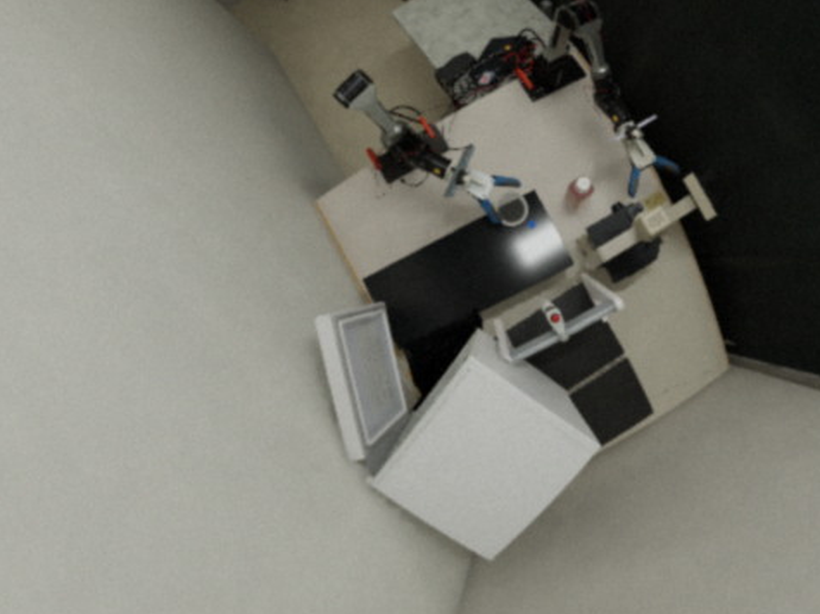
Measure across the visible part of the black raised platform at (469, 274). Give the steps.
Real size ≈ 23.6 cm
Opposite edges: (448, 234), (487, 308)
Apparent size = √((487 − 448)² + (308 − 234)²) = 84 px
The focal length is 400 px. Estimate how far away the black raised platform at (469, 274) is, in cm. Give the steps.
Depth = focal length × real size ÷ apparent size = 400 × 23.6 ÷ 84 = 112.4 cm
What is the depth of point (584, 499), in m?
0.893
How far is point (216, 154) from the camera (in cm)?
95.8
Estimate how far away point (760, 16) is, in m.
0.431
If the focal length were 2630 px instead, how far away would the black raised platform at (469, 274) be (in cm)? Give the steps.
Depth = focal length × real size ÷ apparent size = 2630 × 23.6 ÷ 84 = 738.9 cm
